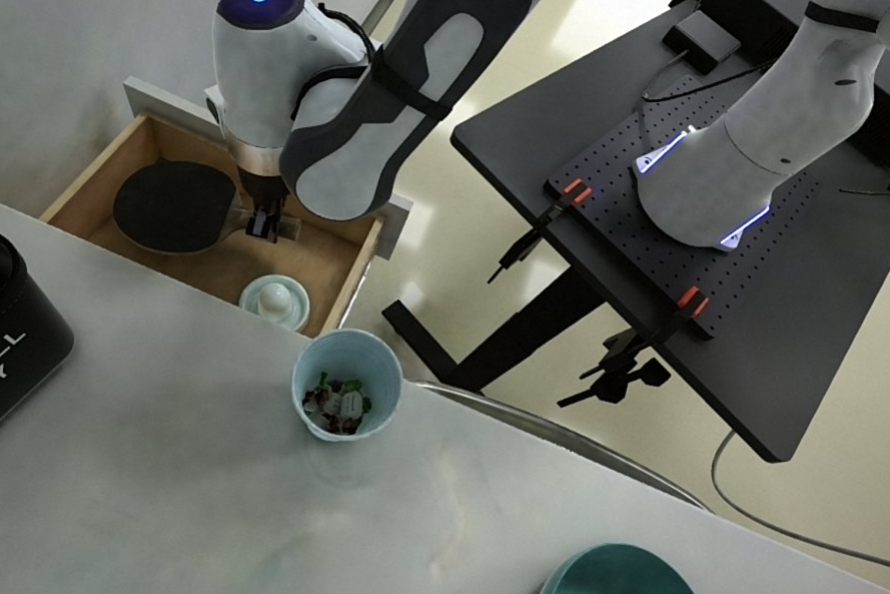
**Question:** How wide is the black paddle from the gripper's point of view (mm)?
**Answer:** About 161 millimetres.

